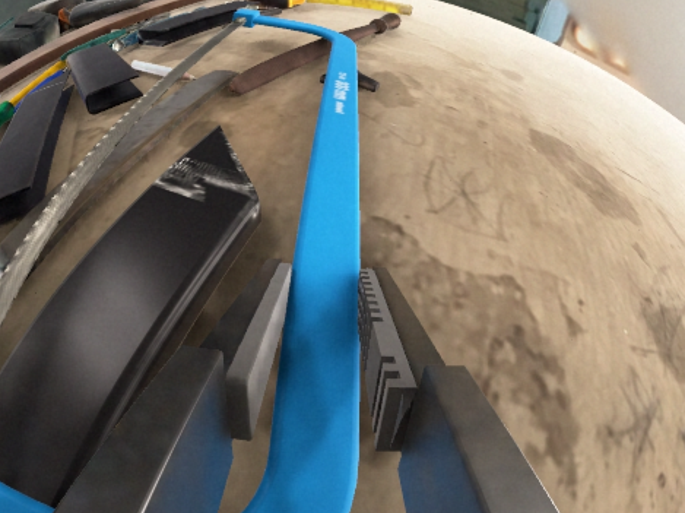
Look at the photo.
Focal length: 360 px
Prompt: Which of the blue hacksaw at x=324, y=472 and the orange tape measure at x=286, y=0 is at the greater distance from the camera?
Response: Probably the orange tape measure.

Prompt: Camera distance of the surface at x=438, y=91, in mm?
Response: Maybe 255mm.

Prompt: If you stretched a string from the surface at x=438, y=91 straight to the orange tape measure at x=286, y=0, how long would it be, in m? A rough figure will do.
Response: Roughly 0.28m in a straight line.

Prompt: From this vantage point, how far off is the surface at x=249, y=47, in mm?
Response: I'd say 269mm.

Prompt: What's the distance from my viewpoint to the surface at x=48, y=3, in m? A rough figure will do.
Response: The depth is 0.29m.

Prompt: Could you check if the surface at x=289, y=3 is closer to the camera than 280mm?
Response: no

